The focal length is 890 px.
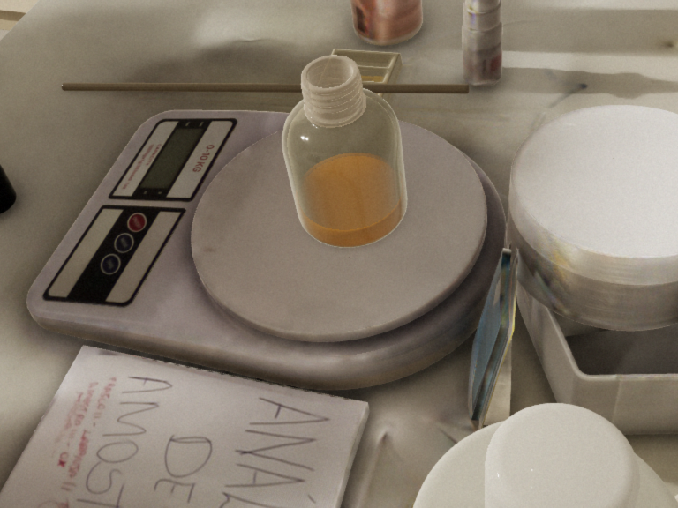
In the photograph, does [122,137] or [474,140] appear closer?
[474,140]

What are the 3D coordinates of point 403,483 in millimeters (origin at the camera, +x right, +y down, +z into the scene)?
(28, 100, 386)

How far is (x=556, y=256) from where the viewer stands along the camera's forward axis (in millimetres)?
359

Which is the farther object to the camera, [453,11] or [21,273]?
[453,11]

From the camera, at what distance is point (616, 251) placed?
13.49 inches

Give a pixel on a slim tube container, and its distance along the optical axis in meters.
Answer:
(489,47), 0.532 meters

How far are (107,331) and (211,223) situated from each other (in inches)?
2.97

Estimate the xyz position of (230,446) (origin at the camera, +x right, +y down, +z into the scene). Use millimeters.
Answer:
(-49, 87, 397)

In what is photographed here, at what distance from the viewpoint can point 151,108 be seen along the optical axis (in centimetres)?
58.4

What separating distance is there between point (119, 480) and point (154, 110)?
0.275m

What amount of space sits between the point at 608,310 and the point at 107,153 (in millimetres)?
333

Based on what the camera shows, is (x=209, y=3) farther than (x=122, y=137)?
Yes

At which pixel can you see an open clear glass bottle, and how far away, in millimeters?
[342,170], 389 millimeters

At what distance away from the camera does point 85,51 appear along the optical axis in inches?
25.18

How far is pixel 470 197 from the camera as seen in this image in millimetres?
442

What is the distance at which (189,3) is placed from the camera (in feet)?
2.179

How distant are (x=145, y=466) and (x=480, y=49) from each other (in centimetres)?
30.9

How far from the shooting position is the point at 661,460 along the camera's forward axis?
14.97 inches

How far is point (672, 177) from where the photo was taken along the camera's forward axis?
1.205ft
